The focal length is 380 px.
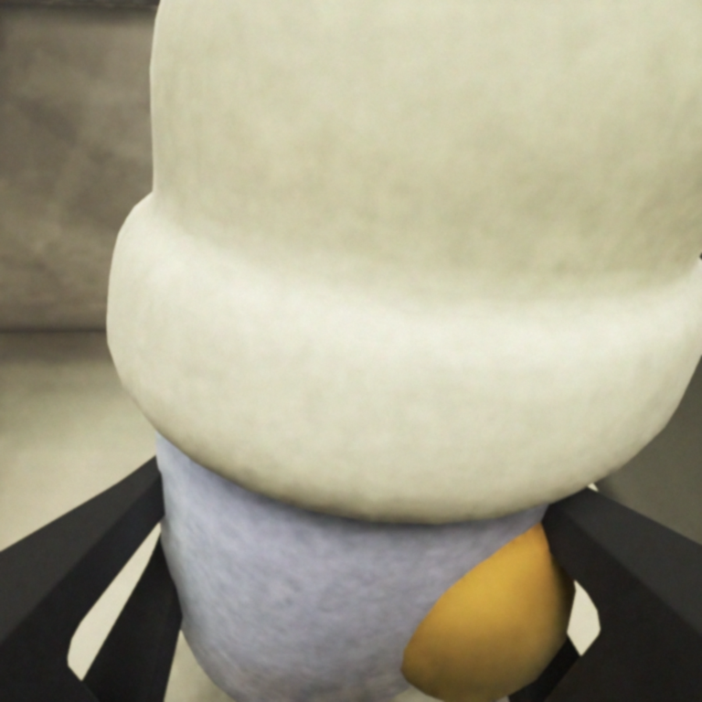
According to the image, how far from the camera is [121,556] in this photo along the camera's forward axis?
6.4 centimetres

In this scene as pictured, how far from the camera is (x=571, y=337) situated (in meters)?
0.04

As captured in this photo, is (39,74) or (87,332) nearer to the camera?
(39,74)

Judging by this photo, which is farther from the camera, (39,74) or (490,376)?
(39,74)

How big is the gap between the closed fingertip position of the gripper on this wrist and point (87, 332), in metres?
0.30

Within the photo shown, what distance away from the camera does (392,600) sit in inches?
2.48

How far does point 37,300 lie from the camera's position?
302 mm

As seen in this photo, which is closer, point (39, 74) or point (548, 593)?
point (548, 593)

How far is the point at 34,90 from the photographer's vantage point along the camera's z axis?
0.758 ft

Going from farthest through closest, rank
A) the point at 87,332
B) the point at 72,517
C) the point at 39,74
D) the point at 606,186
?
the point at 87,332, the point at 39,74, the point at 72,517, the point at 606,186

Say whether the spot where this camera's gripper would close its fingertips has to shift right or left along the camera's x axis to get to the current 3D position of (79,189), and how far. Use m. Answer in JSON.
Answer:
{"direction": "left", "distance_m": 0.180}

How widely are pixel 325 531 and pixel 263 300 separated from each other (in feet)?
0.12

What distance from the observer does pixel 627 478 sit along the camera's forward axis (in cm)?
17.9

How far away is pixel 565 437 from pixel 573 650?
71mm

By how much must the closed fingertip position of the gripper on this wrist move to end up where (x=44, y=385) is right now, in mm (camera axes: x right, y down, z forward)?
(-200, -2, 143)

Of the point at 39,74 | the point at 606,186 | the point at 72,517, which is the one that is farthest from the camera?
the point at 39,74

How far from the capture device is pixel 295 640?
70mm

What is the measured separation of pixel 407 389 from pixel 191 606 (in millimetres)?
79

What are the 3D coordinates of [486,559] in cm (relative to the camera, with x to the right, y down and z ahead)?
(2.3, 3.5, 6.4)

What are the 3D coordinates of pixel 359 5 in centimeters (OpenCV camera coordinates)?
(0.1, -2.6, 2.9)

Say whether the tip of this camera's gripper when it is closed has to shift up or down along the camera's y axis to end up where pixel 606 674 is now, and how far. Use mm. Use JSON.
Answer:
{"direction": "down", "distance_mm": 21}

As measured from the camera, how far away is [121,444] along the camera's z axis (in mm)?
212

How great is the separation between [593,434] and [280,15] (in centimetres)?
5.0

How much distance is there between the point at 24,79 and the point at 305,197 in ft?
1.01

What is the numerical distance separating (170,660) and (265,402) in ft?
0.27

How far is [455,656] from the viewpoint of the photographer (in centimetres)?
6.7

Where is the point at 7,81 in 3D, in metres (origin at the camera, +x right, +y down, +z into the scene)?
(-0.205, -0.161, 0.228)
